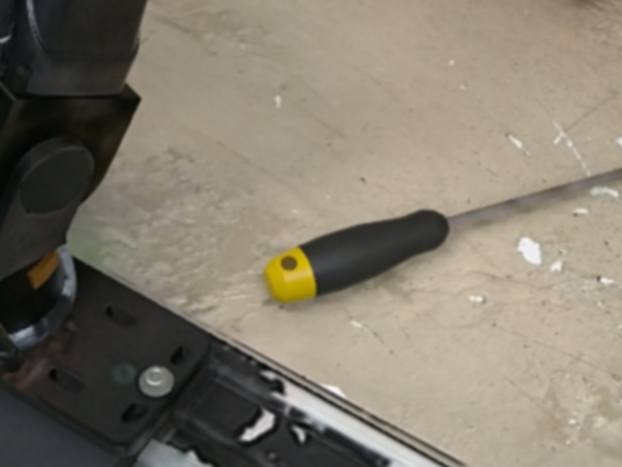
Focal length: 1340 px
Prompt: Given pixel (x=617, y=0) and the screwdriver at pixel (x=317, y=265), return the one farther from the camera.
A. pixel (x=617, y=0) B. the screwdriver at pixel (x=317, y=265)
Response: A.

Prompt: More than 40cm between the camera and pixel (x=149, y=112)?
A. Yes B. No
Response: A.

Prompt: How much extra depth does pixel (x=202, y=5) have over pixel (x=464, y=248)?
A. 4cm B. 2cm C. 6cm D. 10cm
Response: D.

Prompt: What's the range from the camera to pixel (x=441, y=420)?
A. 99cm B. 62cm
Response: B.

Prompt: How far would I have to move to get from pixel (x=441, y=420) to the screwdriver at pixel (x=317, y=265) in a straight line?
A. 45cm B. 97cm C. 9cm D. 20cm
Response: C.

Prompt: How far are pixel (x=202, y=5) and pixel (x=490, y=314) from each other?
A. 15cm B. 45cm C. 26cm D. 76cm
Response: C.

